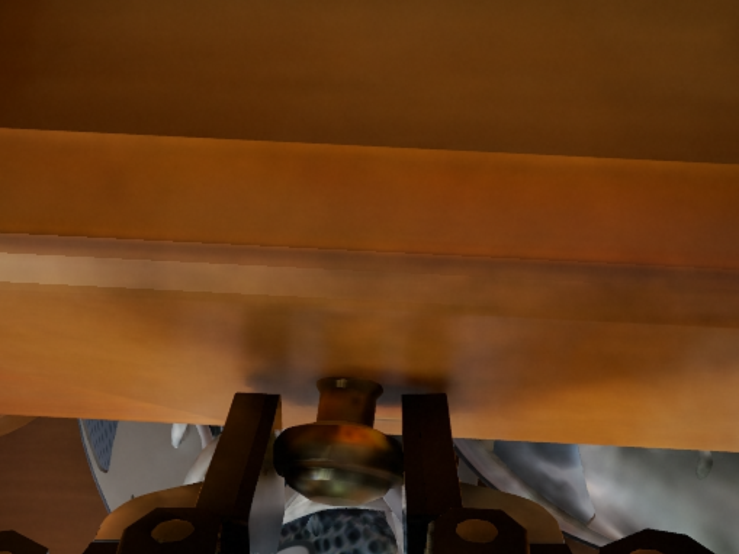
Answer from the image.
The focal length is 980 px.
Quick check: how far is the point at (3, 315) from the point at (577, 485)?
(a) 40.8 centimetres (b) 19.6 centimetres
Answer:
b
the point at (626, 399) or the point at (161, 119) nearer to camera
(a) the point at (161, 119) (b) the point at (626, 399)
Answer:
b
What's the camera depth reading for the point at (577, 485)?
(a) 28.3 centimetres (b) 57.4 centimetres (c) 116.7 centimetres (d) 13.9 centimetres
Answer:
a
